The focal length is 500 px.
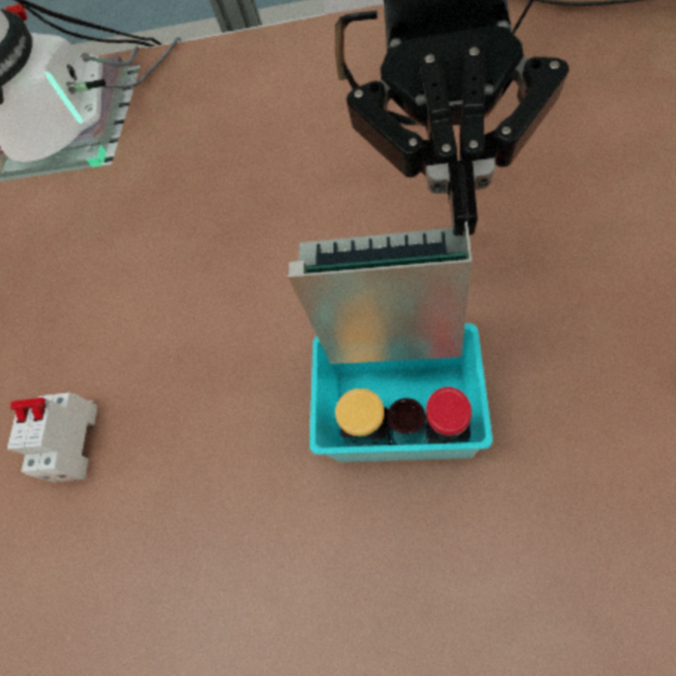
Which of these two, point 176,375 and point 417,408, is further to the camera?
point 176,375

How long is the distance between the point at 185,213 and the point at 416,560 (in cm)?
50.2

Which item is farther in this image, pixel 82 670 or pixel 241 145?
pixel 241 145

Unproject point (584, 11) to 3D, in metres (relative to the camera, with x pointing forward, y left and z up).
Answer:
(0.700, -0.338, 0.449)

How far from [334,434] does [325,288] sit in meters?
0.22

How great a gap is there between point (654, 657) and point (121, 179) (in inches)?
31.18

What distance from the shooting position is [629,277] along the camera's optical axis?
51.3 centimetres

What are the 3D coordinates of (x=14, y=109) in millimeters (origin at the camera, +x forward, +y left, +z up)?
(678, 440, 310)

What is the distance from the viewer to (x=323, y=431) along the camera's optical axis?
1.456 ft

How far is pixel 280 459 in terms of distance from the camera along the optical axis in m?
0.49

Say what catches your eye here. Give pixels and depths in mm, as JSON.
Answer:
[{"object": "grey metal power supply", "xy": [383, 313], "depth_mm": 322}, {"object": "white circuit breaker", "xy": [45, 419], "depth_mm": 475}]

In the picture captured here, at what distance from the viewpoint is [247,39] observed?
0.81 meters

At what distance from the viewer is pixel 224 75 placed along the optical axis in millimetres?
784

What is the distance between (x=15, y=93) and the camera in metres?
0.67

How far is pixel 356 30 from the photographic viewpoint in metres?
0.77

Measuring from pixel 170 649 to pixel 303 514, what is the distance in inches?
6.24

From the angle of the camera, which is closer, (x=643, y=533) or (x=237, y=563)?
(x=643, y=533)

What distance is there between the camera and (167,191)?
69.0 centimetres
